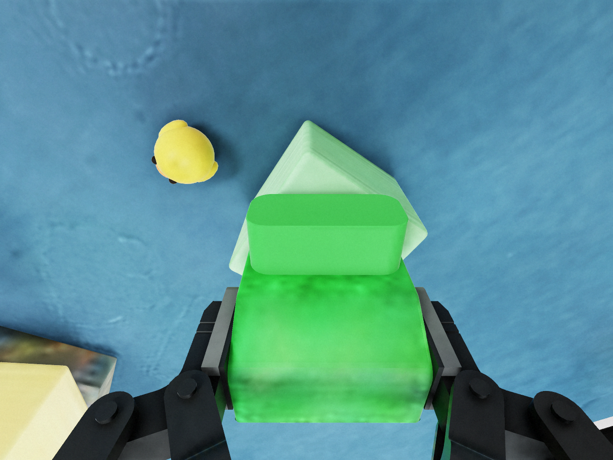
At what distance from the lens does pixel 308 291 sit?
0.358 feet

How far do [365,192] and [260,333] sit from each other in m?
0.07

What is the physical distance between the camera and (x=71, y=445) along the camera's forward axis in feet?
0.24

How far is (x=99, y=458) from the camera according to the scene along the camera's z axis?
0.233ft

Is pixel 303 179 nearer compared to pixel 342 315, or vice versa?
pixel 342 315

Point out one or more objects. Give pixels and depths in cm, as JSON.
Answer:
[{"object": "small yellow duck", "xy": [190, 157], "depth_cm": 16.7}, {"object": "green toy block", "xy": [359, 319], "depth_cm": 10.3}]

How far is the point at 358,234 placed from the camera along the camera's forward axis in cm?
10.8

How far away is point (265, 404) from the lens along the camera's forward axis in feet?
0.33

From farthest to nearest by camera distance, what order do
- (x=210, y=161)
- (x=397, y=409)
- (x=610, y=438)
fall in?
(x=610, y=438)
(x=210, y=161)
(x=397, y=409)

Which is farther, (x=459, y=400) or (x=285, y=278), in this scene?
(x=285, y=278)

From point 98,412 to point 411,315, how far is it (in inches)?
3.59

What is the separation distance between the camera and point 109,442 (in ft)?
0.24

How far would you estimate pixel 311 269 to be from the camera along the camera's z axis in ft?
0.38

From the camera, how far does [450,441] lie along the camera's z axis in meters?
0.07

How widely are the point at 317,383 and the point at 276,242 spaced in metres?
0.05

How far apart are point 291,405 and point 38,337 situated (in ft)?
0.94

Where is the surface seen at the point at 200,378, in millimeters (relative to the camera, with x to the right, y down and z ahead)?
(-29, 41, 88)

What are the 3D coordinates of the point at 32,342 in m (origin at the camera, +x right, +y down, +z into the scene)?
(-0.231, 0.095, 0.268)
